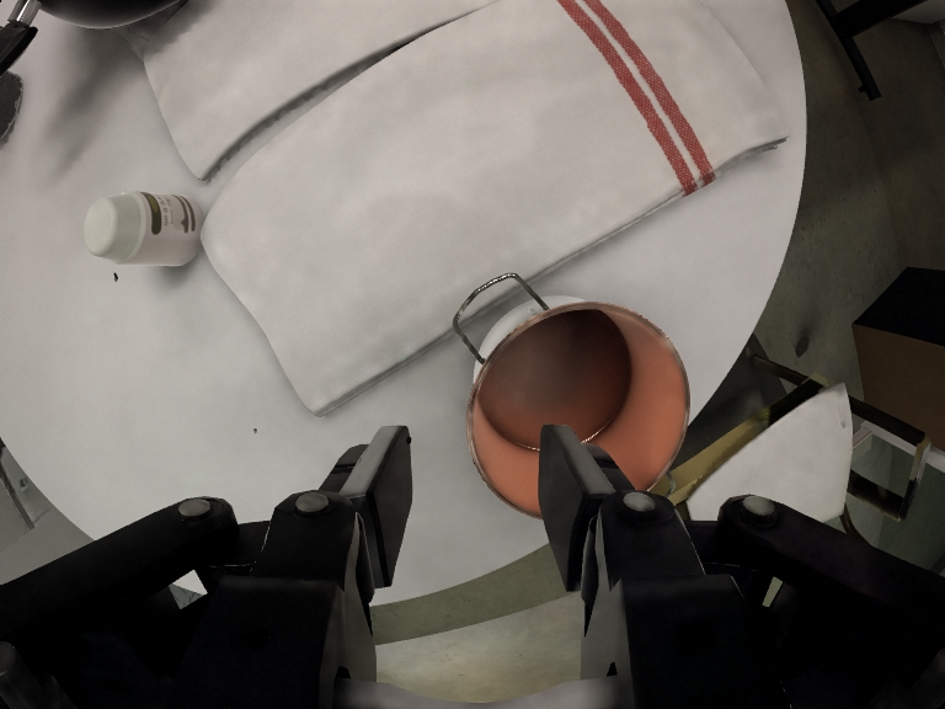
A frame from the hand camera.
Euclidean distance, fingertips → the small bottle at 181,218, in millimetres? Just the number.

204

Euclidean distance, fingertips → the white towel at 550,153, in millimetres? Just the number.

161

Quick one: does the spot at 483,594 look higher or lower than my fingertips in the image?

lower

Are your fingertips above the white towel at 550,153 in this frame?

no

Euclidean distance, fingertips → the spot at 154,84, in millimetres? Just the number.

301

